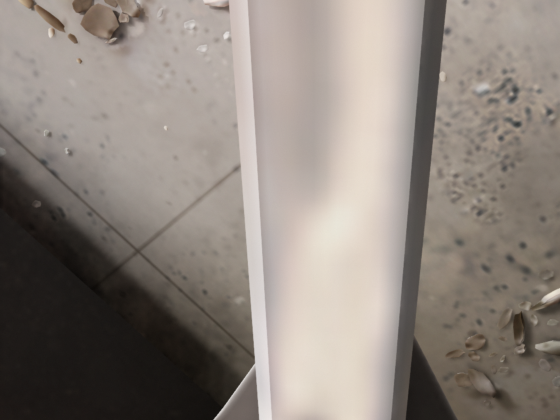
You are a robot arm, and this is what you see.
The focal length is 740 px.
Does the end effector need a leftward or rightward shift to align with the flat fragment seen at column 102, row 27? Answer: left
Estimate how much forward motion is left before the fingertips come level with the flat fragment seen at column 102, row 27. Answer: 31.1 cm
